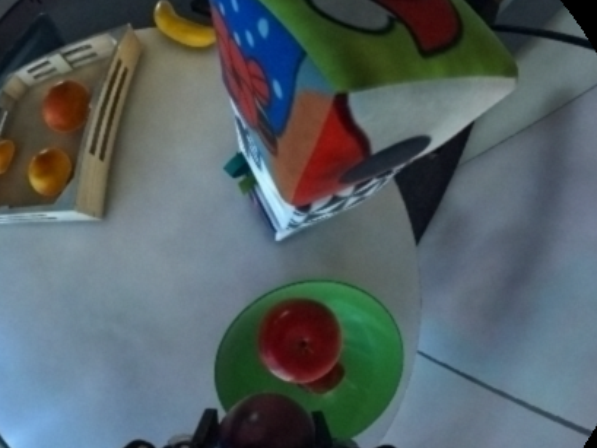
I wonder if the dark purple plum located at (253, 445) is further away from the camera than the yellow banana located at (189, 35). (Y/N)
N
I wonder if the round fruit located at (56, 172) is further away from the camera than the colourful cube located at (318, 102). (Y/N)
Y
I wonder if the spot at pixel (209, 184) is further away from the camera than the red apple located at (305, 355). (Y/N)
Y
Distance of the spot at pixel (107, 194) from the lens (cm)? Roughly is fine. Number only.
25
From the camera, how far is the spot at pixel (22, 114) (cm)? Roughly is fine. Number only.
24
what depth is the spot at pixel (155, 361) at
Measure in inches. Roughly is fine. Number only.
9
